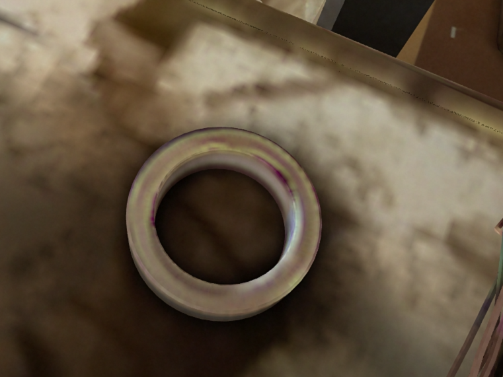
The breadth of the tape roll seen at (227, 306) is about 1.9 in.
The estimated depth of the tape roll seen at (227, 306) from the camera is 5.7 in.
